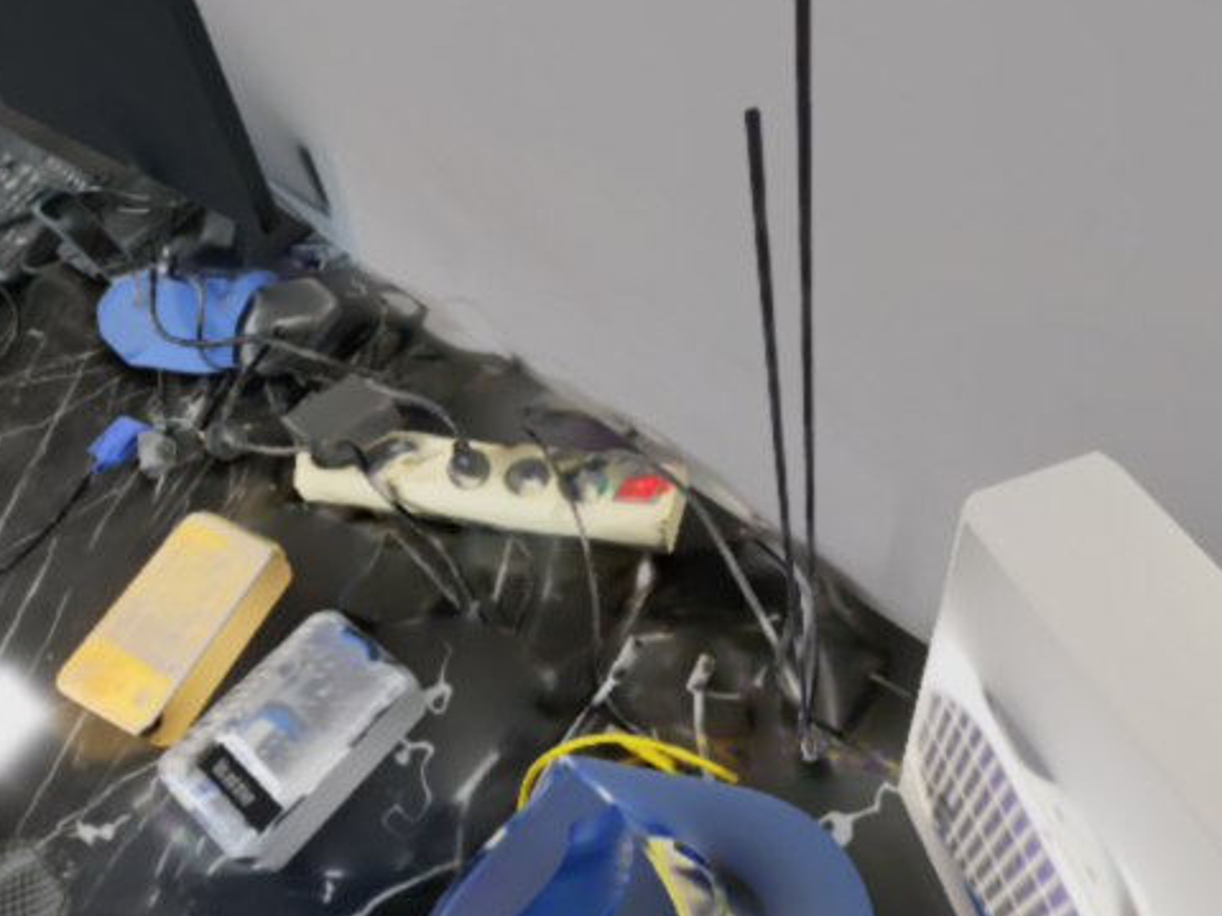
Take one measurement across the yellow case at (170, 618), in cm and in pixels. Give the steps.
Real size ≈ 10.4 cm
Edge pixels: (127, 588), (234, 663)
Apparent size = √((234 - 127)² + (663 - 588)²) = 131 px
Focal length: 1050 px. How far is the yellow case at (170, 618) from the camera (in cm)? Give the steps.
Distance from the camera = focal length × real size / apparent size = 1050 × 10.4 / 131 = 83.4 cm
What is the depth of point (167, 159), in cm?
100.2
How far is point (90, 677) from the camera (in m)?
0.779
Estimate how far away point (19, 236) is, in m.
1.134
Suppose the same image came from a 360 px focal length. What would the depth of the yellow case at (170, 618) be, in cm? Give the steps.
Distance from the camera = focal length × real size / apparent size = 360 × 10.4 / 131 = 28.6 cm
